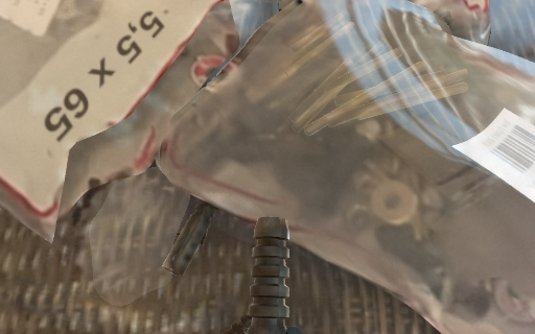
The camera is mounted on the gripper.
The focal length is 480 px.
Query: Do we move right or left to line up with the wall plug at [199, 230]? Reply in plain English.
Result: Aligning the TCP with the wall plug at [199, 230] requires a shift to the left.
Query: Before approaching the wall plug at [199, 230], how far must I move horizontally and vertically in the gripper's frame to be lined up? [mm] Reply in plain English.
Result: The in-plane displacement from the gripper axis to the wall plug at [199, 230] amounts to 33 millimetres left and 26 millimetres down.
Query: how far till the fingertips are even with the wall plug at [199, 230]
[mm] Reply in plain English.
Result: The forward distance from the fingertips along the gripper's pointing direction to the wall plug at [199, 230] is 96 millimetres.
